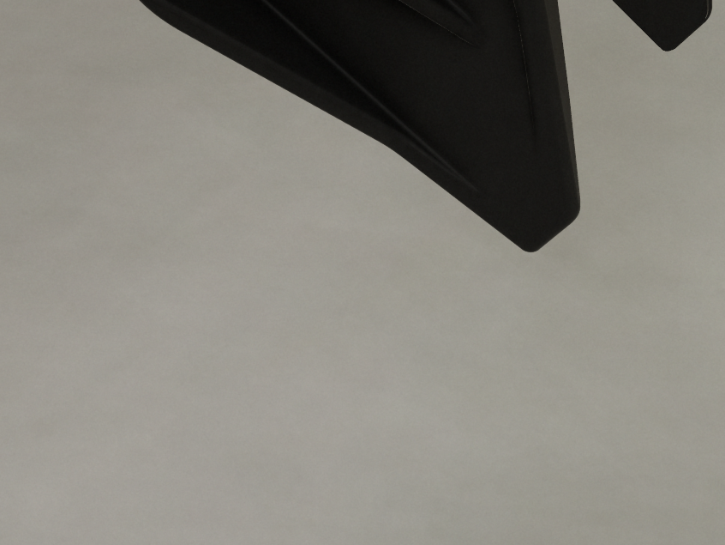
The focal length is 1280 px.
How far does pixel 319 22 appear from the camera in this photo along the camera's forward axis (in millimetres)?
191

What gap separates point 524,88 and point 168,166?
295 millimetres

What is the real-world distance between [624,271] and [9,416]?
0.203 meters

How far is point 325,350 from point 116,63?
18.9cm

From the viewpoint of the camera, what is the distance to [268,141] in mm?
479

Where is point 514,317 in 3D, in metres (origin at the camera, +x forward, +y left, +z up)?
(0.407, -0.048, -0.014)

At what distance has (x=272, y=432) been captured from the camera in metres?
0.363

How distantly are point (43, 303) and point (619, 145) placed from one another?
0.223 m

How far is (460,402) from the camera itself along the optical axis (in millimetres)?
376

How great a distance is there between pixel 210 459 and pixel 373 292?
0.289ft

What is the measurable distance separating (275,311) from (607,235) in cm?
12.1

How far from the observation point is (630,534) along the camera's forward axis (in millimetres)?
340

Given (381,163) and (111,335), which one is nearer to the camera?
(111,335)

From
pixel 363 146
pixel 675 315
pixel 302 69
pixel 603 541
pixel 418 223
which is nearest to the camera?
pixel 302 69

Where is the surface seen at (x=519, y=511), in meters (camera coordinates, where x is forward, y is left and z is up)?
(0.344, -0.043, -0.065)

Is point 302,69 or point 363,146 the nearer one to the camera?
point 302,69

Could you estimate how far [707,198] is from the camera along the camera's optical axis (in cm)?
46.2

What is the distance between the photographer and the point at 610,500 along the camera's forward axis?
0.349 m

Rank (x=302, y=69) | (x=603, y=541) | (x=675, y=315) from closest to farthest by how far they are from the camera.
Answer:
1. (x=302, y=69)
2. (x=603, y=541)
3. (x=675, y=315)

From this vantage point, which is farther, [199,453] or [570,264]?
[570,264]

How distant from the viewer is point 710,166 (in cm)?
47.8

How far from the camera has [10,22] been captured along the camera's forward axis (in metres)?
0.540

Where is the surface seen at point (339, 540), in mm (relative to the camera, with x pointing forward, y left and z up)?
(334, 6, -70)
